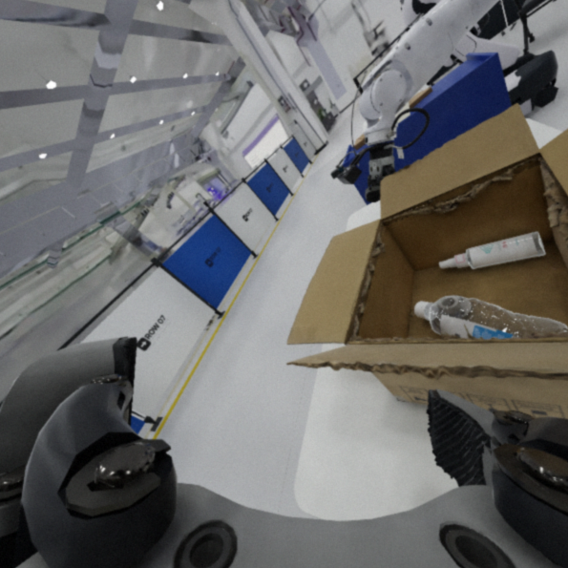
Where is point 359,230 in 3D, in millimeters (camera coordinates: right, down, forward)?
(167, -118, 495)

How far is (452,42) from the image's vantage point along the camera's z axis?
0.458 meters

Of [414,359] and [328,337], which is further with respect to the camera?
[328,337]

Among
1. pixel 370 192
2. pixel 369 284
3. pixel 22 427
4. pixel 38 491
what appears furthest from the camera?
pixel 370 192

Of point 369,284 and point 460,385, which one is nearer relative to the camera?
point 460,385

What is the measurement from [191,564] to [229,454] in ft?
6.118

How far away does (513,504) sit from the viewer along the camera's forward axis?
23 millimetres

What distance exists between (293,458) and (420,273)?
3.878 ft

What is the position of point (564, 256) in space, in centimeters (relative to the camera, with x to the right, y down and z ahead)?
(41.1, -4.1, 33.0)

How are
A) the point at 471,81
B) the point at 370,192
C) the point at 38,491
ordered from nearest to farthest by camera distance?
1. the point at 38,491
2. the point at 370,192
3. the point at 471,81

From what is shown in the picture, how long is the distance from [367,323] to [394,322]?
0.094 meters

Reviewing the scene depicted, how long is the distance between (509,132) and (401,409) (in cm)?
46.2

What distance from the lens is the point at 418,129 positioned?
1.038m

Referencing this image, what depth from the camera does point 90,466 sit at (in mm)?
23

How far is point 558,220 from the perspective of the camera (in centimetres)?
24.8

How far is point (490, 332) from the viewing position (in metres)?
0.297

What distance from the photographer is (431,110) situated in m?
0.981

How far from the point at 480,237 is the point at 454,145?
6.86 inches

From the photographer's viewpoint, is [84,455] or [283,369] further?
[283,369]

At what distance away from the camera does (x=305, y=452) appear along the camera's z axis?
1.360 ft

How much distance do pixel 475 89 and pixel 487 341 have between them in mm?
1246

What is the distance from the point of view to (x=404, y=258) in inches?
19.81

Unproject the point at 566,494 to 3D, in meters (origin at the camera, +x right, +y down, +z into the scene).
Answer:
(0.026, 0.019, 0.021)
